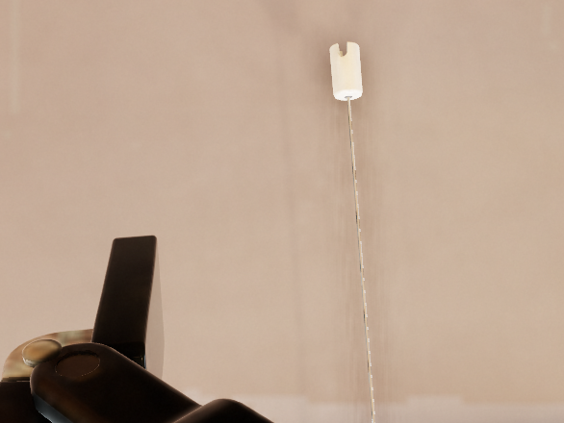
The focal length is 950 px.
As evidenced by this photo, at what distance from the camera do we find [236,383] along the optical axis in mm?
394

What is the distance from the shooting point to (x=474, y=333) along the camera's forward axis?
40.5 centimetres

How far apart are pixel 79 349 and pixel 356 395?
28.9 centimetres

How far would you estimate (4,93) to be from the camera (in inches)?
16.37

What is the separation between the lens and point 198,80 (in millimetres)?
423

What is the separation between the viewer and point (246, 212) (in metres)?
0.411

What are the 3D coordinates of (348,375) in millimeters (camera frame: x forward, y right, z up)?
(398, 28, -68)

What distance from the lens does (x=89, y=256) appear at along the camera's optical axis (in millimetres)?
402

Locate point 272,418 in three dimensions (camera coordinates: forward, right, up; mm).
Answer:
(392, -4, -85)

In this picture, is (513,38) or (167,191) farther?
(513,38)

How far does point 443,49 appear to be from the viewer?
1.424 ft

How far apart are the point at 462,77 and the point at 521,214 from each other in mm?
68

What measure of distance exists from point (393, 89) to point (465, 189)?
0.181 feet

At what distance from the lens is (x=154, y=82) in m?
0.421

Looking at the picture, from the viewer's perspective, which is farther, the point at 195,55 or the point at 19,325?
the point at 195,55

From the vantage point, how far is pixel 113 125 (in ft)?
1.364

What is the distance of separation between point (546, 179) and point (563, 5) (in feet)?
0.279

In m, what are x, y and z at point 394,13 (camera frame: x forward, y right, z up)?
(0.436, 0.051, 0.091)

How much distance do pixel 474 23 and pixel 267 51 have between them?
97mm

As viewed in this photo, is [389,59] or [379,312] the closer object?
[379,312]
